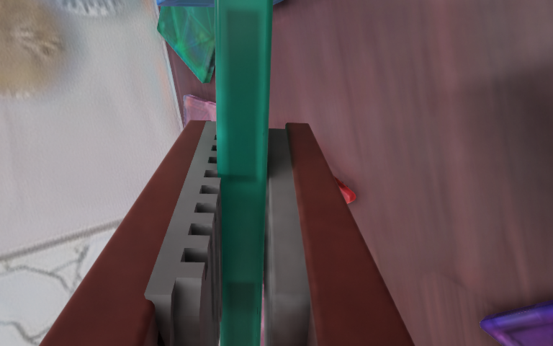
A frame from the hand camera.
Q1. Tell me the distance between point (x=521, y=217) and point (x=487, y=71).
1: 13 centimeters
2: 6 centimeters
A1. 2

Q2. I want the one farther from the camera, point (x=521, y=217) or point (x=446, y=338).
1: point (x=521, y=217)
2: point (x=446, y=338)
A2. 2

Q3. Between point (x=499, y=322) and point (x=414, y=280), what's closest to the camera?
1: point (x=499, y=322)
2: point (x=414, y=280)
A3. 1

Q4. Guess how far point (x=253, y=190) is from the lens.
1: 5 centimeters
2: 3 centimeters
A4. 1

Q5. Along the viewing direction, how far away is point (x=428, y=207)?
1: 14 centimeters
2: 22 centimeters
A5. 2

